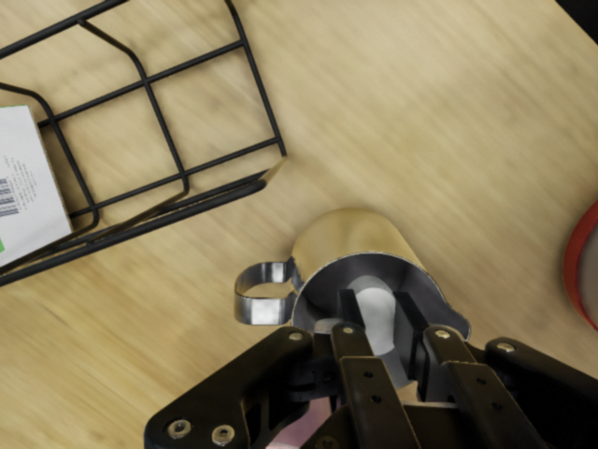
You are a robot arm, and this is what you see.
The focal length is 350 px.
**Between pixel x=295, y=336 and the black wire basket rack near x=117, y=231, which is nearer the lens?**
Pixel x=295, y=336

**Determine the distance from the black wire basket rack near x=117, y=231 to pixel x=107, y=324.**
5.9 inches

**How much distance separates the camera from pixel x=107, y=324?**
9.9 inches

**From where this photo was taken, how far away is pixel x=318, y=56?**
8.2 inches

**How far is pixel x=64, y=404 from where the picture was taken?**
10.6 inches

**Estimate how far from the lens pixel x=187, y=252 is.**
9.3 inches

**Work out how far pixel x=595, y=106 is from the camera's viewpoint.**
8.2 inches

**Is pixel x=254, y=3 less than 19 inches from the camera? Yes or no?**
Yes

